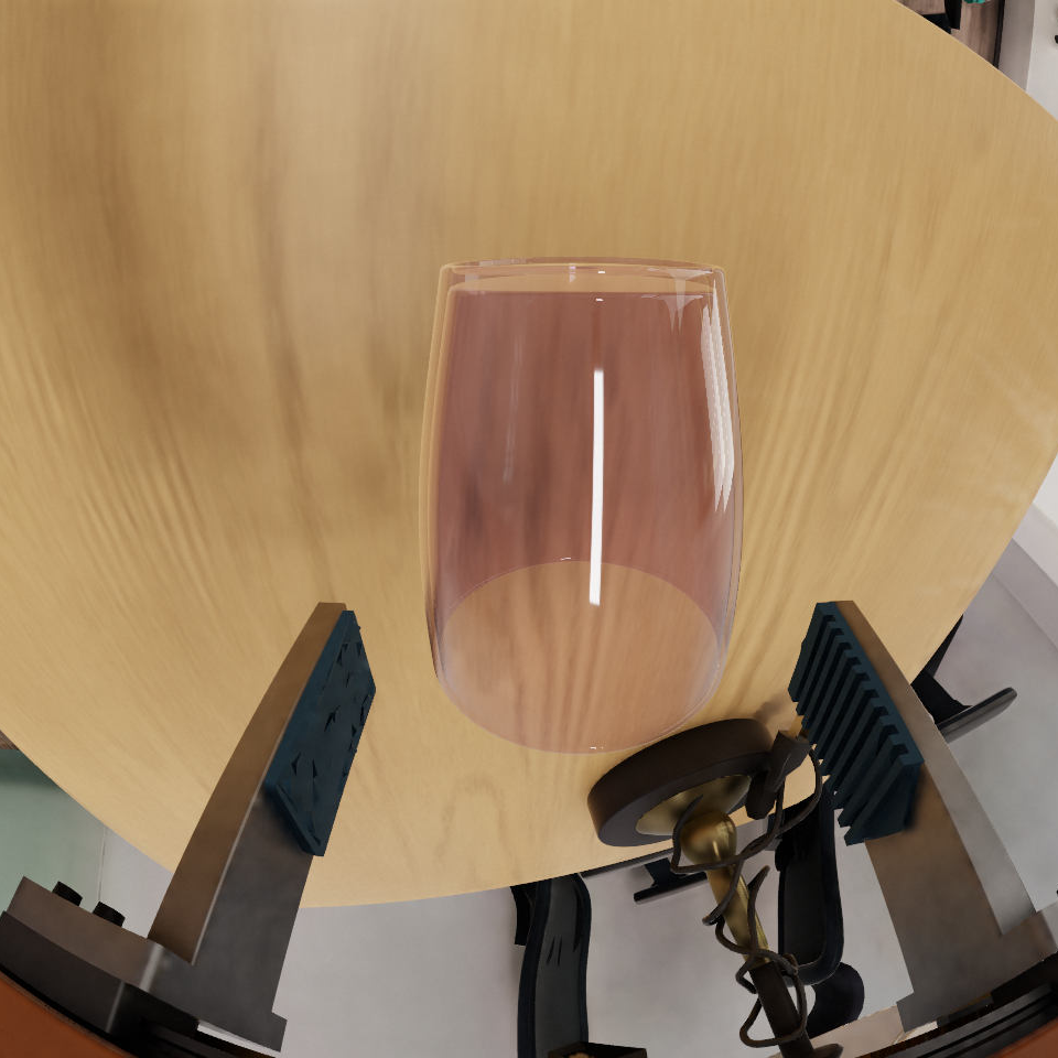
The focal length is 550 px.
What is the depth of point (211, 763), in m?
0.213
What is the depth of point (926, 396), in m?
0.181
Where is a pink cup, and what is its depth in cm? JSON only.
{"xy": [527, 494], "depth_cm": 8.7}
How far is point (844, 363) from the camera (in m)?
0.161
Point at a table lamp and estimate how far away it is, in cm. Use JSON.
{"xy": [703, 778], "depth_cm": 28.6}
